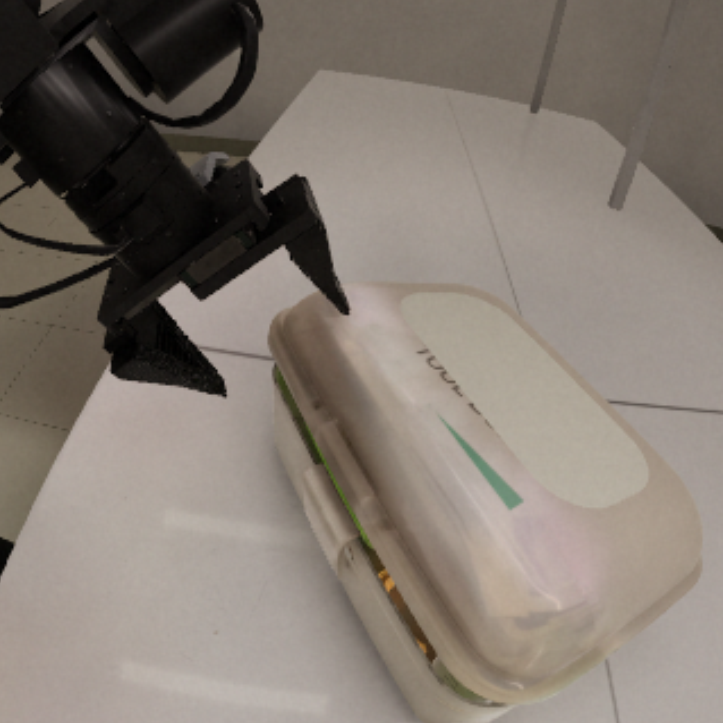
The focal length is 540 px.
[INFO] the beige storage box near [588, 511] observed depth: 22.1 centimetres
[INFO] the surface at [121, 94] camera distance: 20.8 centimetres
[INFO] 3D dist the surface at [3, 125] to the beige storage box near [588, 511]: 30.7 centimetres
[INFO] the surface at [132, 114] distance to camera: 21.2 centimetres
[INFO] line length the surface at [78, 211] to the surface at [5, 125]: 5.4 centimetres
